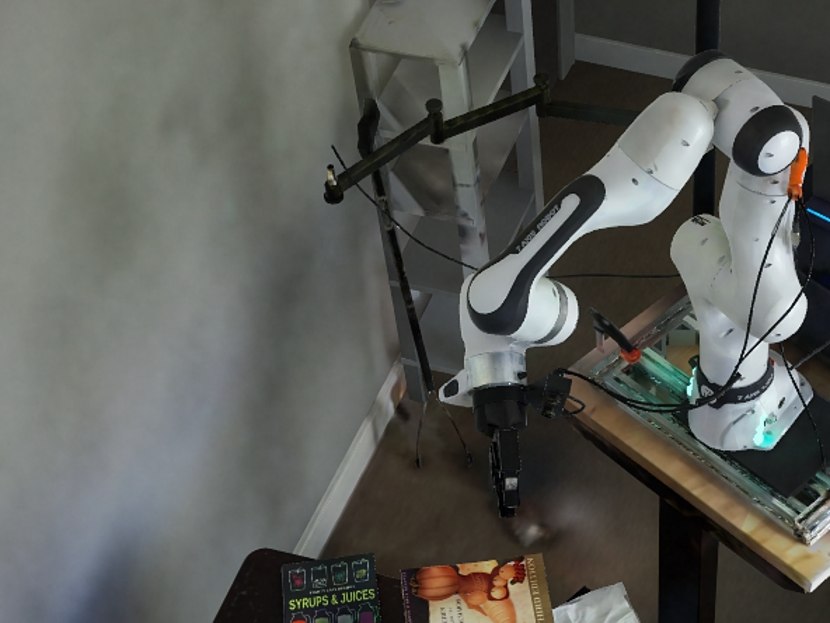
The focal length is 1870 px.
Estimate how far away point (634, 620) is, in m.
2.938
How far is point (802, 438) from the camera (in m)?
3.101
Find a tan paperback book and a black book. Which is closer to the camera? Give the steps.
Tan paperback book: pixel (463, 594), depth ≈ 262.9 cm
Black book: pixel (339, 606), depth ≈ 292.7 cm
Depths: 262.9 < 292.7
Answer: tan paperback book
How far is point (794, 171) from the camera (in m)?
2.643
